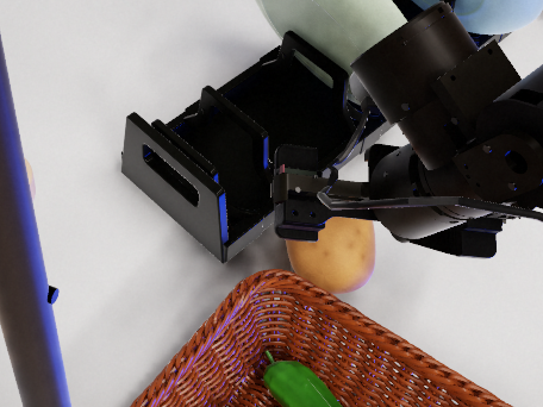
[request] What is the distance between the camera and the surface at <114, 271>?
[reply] Maybe 75cm.
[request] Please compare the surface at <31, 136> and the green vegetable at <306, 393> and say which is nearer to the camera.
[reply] It looks like the green vegetable at <306, 393> is nearer.
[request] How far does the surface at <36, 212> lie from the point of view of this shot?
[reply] Maybe 78cm.
